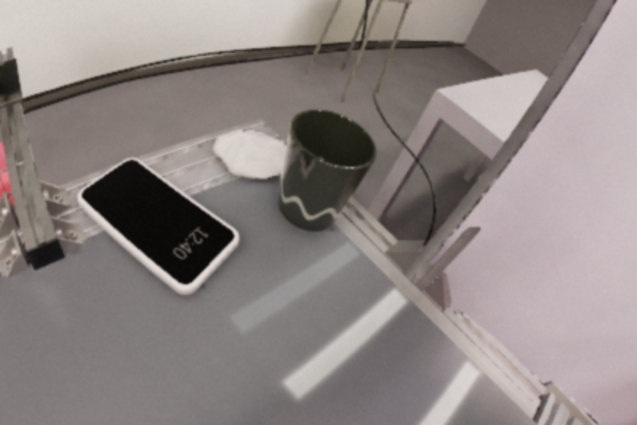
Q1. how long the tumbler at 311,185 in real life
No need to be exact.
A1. Around 5 inches

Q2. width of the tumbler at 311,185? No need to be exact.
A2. Around 3 inches

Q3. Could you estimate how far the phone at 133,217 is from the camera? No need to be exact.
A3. Around 12 inches

